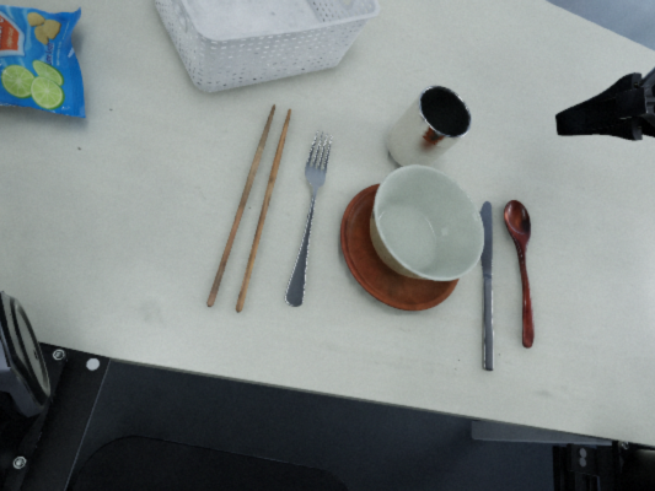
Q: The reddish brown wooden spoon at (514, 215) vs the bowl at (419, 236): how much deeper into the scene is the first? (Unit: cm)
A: 8.3
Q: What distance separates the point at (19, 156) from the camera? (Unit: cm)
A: 40.9
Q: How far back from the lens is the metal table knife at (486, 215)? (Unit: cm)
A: 58.6
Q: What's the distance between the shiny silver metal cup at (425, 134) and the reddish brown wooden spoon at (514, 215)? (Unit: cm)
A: 18.3
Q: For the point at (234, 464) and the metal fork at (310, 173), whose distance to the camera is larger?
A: point at (234, 464)
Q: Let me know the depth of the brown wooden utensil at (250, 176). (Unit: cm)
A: 47.9
